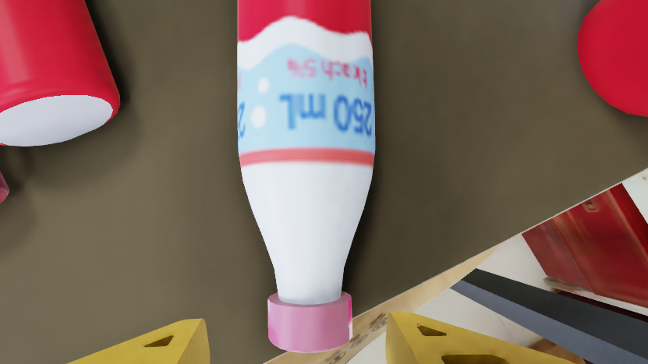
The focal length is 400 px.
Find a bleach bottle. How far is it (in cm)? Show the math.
Pixel: (294, 177)
Edge pixels: (237, 120), (374, 119)
Apparent size = sqrt((374 - 237)**2 + (120 - 119)**2) = 137 px
Real size ~ 4.2 cm
Distance = focal length * real size / apparent size = 400 * 4.2 / 137 = 12.3 cm
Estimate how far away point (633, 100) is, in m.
0.144
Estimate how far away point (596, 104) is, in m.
0.152
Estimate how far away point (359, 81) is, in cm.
12.0
